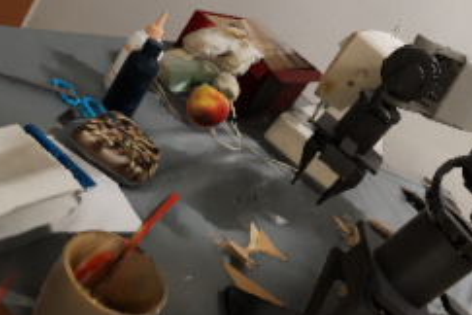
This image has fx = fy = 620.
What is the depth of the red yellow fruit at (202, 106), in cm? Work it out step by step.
Physical span ≈ 6.9 cm
Opposite edges: (186, 106), (228, 106)
Span in the image = 228 - 186 = 42 px
Distance = focal length · physical span / span in the image = 620 · 6.9 / 42 = 101.9 cm
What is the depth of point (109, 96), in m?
0.880
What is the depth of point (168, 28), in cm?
252.3
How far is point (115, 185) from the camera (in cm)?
73.2
